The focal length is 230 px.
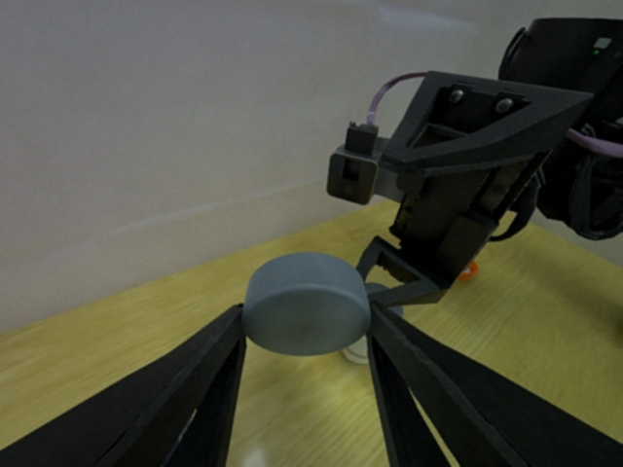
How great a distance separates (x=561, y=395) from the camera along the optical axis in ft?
0.877

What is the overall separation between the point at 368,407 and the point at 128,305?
318mm

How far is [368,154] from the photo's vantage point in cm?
18.1

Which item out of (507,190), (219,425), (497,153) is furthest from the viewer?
(507,190)

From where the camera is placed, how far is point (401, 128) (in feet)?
0.323

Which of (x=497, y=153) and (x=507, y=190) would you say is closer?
(x=497, y=153)

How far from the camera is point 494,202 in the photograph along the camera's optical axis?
0.457 ft

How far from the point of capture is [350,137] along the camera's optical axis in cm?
17.9

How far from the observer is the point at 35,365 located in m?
0.242

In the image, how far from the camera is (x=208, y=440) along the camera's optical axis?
0.218 ft

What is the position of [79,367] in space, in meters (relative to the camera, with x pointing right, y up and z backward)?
(-0.248, -0.143, -0.244)

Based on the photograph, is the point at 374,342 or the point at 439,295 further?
the point at 439,295

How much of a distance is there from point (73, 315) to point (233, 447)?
0.830 feet

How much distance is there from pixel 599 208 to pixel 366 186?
164 mm

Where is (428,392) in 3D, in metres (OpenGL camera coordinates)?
(0.025, -0.034, -0.049)

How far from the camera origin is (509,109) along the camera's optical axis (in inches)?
3.85

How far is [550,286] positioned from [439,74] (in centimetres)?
47.3
